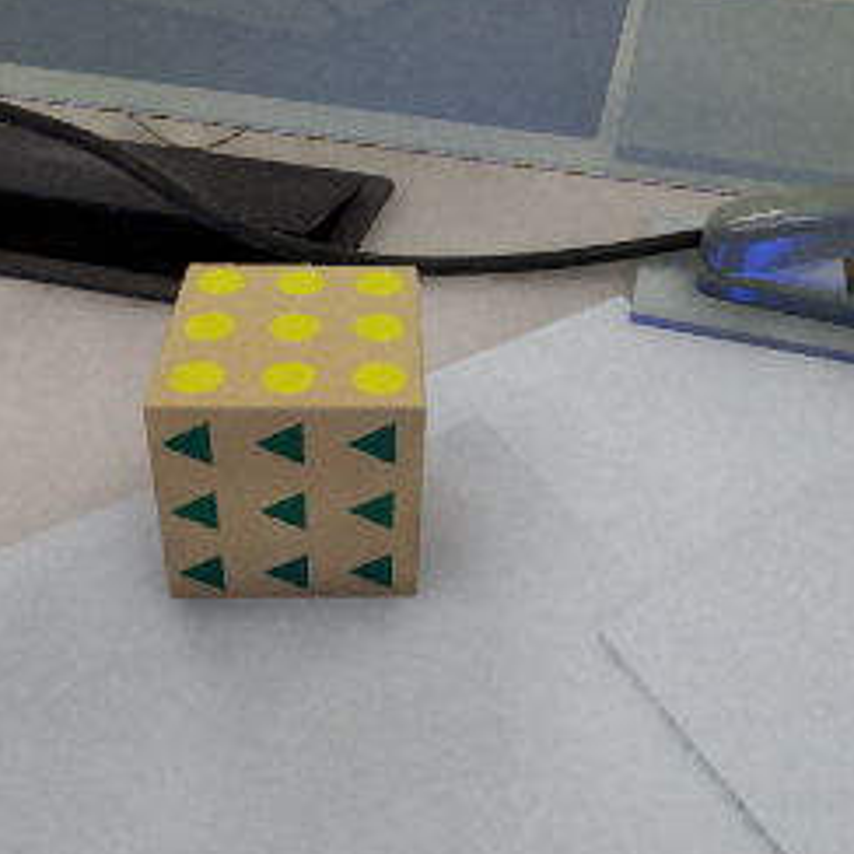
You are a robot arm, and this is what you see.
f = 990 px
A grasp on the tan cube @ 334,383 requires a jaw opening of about 57 mm.
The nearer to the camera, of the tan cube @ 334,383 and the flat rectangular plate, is the tan cube.
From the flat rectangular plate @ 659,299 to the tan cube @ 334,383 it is 167 mm.
